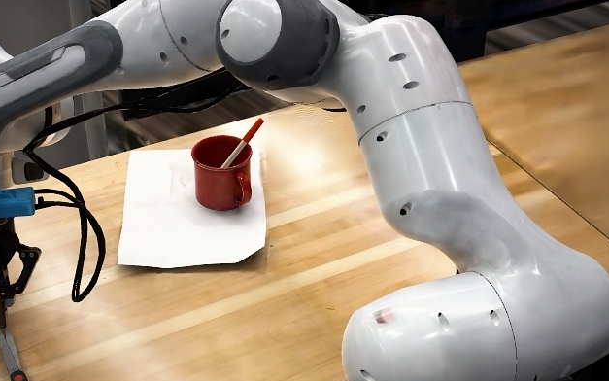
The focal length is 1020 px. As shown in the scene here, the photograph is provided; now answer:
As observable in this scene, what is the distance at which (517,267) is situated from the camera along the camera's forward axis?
2.808 ft

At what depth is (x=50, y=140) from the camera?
47.43 inches

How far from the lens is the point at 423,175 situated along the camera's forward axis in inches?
34.14

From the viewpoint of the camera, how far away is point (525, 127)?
170.3 centimetres

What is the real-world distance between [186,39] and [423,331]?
1.346 feet

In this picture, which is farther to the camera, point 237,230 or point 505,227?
point 237,230

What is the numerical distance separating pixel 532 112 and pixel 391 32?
88.9 cm

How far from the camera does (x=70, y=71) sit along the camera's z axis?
104.9 cm

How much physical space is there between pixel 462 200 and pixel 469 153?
0.044 m

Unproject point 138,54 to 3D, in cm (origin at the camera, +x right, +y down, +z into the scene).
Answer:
(-17.1, -14.0, 104.7)

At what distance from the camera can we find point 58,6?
7.561ft

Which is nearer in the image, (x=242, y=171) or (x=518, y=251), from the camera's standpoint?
(x=518, y=251)

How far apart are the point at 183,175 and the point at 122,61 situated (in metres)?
0.538

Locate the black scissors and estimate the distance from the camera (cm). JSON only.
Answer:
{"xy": [8, 350], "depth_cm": 125.5}

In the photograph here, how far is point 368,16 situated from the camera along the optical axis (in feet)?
3.490

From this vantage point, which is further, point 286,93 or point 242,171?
point 242,171

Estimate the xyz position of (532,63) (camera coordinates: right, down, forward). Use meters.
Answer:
(0.419, -0.233, 1.877)

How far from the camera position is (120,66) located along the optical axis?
1.053 metres

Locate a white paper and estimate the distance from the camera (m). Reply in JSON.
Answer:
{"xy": [146, 237], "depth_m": 1.441}
